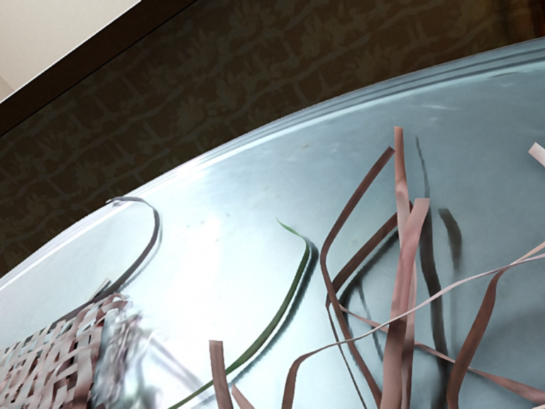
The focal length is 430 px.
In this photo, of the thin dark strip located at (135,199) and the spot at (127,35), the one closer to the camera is the thin dark strip located at (135,199).
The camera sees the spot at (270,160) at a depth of 333 millimetres.
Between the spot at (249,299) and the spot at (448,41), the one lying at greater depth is the spot at (448,41).
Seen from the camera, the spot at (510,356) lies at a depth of 139 millimetres.
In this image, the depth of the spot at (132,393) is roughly 217 millimetres.
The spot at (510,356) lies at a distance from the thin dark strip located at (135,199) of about 348 millimetres.
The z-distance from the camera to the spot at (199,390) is 189 millimetres.
